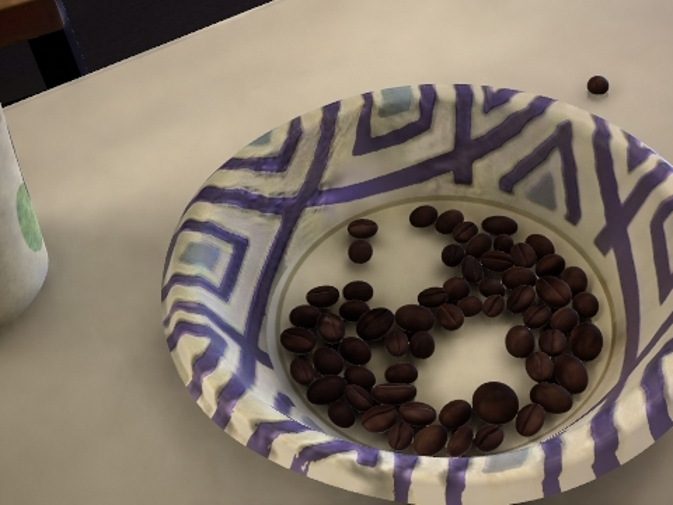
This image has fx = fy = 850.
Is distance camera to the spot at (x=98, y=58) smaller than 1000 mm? no
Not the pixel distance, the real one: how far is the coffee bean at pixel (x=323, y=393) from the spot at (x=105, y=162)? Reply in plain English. I'd say 146 mm.
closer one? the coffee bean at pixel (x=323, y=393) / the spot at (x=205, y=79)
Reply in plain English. The coffee bean at pixel (x=323, y=393) is closer.
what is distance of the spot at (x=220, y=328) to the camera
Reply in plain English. Around 227 mm.
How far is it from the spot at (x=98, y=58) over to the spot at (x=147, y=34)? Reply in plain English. Around 136 mm, point to point.
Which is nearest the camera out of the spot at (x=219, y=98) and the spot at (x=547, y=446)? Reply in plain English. Should be the spot at (x=547, y=446).
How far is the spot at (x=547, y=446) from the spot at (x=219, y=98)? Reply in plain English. ~215 mm
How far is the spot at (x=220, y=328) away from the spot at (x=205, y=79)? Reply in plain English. I get 164 mm.
